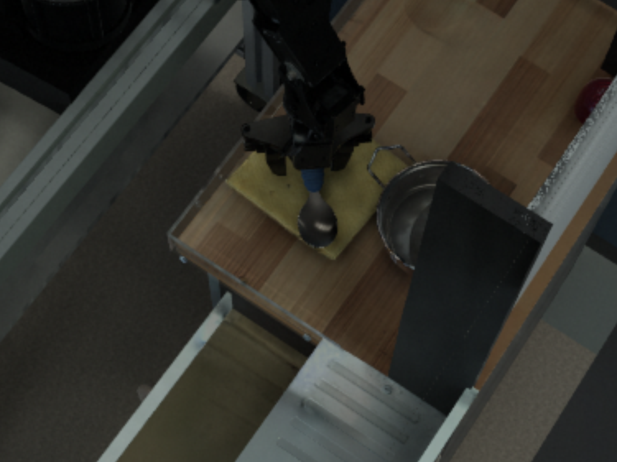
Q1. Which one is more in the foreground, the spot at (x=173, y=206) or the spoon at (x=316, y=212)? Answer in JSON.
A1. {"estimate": "spoon at (x=316, y=212)"}

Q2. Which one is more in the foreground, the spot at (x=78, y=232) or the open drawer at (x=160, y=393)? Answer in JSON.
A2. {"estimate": "open drawer at (x=160, y=393)"}

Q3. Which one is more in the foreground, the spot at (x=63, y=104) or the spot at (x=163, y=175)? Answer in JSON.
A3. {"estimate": "spot at (x=63, y=104)"}

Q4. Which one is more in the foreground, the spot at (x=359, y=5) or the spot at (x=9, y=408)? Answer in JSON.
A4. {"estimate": "spot at (x=359, y=5)"}

